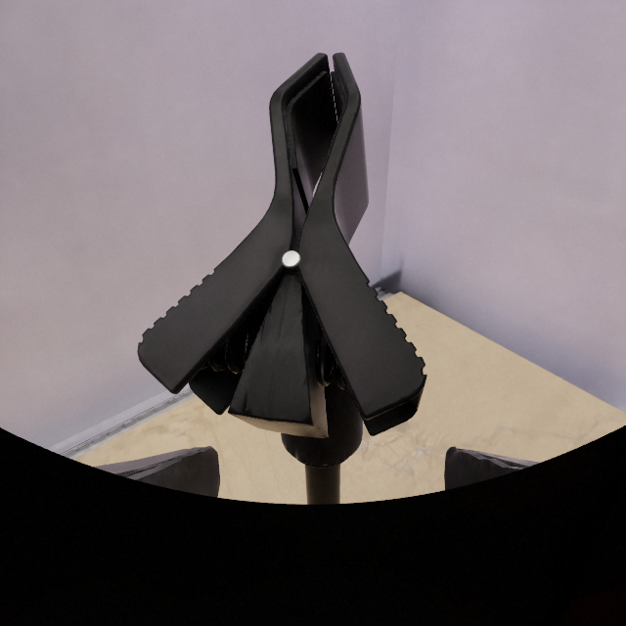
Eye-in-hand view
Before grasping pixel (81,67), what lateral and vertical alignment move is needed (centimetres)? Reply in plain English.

To point right at pixel (81,67), I need to shift 17.3 centimeters left and 6.7 centimeters up.

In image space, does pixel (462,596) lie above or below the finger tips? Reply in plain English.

In the picture, pixel (462,596) is below the finger tips.

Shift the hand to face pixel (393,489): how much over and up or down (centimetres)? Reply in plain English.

Along its own axes, the gripper should go toward pixel (393,489) by 6.3 centimeters right and 24.3 centimeters down.

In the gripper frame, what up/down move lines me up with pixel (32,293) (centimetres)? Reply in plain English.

The up/down move of the end effector in its own frame that lines it up with pixel (32,293) is 9.6 centimeters down.

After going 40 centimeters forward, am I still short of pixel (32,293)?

No

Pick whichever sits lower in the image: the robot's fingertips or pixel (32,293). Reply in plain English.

The robot's fingertips are lower in the image.

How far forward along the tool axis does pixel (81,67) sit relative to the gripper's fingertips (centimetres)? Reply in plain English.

Looking down the gripper's axis, the fingertips are behind pixel (81,67) by 30.1 centimeters.

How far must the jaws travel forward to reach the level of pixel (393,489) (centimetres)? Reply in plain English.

Only counting the approach direction, pixel (393,489) is forward of the fingertip plane by 18.6 centimeters.

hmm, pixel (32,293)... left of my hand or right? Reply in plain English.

Relative to my fingers, pixel (32,293) is on my left.

